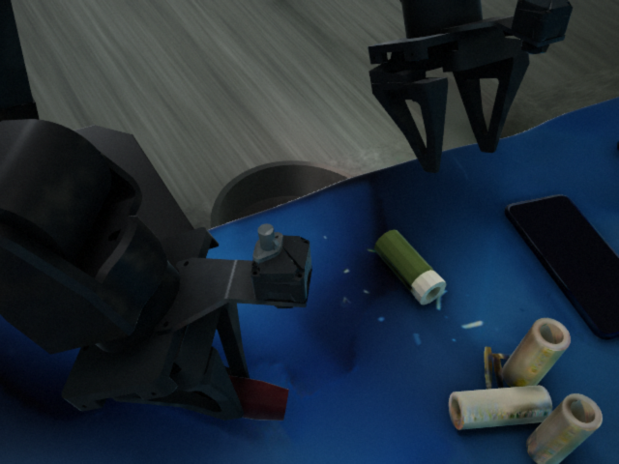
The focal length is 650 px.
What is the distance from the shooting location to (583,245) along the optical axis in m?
0.600

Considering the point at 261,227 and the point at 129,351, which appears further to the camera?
the point at 129,351

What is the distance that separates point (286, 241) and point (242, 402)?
0.440 feet

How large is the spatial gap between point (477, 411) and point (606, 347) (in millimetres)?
154

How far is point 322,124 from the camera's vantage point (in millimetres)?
1899

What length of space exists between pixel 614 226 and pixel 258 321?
0.368 meters

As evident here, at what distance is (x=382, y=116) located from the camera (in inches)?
77.25

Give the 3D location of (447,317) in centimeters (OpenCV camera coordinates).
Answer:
(11.3, 7.0, 53.2)

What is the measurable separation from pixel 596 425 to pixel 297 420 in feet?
0.640

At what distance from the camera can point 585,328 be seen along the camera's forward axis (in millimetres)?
544

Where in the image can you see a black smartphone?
[574,243]

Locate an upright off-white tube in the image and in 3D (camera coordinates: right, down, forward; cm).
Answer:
(568, 429), at (16.6, 12.7, 41.7)

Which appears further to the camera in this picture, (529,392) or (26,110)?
(26,110)

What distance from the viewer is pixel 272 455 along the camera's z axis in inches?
17.13

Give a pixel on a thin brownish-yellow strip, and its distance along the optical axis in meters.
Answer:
[486, 355], 0.509 meters

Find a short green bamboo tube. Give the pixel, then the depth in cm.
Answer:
(415,272), 52.8 cm

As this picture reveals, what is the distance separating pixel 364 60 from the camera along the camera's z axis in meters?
2.153

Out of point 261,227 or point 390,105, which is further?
point 390,105

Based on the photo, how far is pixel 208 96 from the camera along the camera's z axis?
6.285ft

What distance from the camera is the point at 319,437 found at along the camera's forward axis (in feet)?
1.471

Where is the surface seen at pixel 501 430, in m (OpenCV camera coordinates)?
(0.139, 0.144, 0.470)
